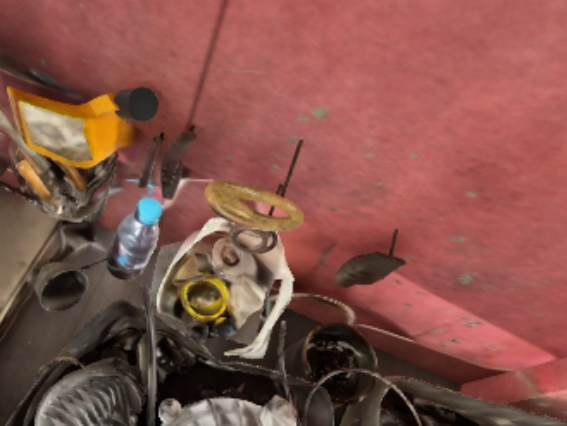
The distance from the camera to the clear plastic water bottle near (128, 247) comes out to 623 mm.
Relative to the camera, the point at (4, 266) sits at a depth of 610 mm.
Judging by eye, the orange container near (90, 140) is 518 mm from the camera.
From the orange container near (90, 140) to the clear plastic water bottle near (128, 247) it is 150 mm.
The estimated depth of the point at (249, 268) from the camera is 676 mm.
Along the optical axis, the point at (0, 181) is offset behind the point at (107, 380) by 176 mm.
